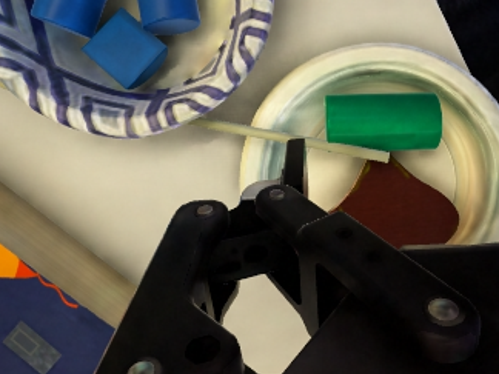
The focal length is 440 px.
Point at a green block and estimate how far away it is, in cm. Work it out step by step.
Location: (362, 120)
Edges: (324, 121), (441, 121)
Size in the image = 441 - 324 = 117 px
Actual size ≈ 6.0 cm
Depth = focal length × actual size / size in the image = 440 × 6.0 / 117 = 22.6 cm
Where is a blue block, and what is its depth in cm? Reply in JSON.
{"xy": [167, 0], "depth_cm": 21.9}
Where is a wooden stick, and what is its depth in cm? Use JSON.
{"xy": [250, 133], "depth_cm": 23.1}
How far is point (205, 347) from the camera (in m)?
0.077
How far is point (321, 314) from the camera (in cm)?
10.3
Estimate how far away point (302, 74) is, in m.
0.235
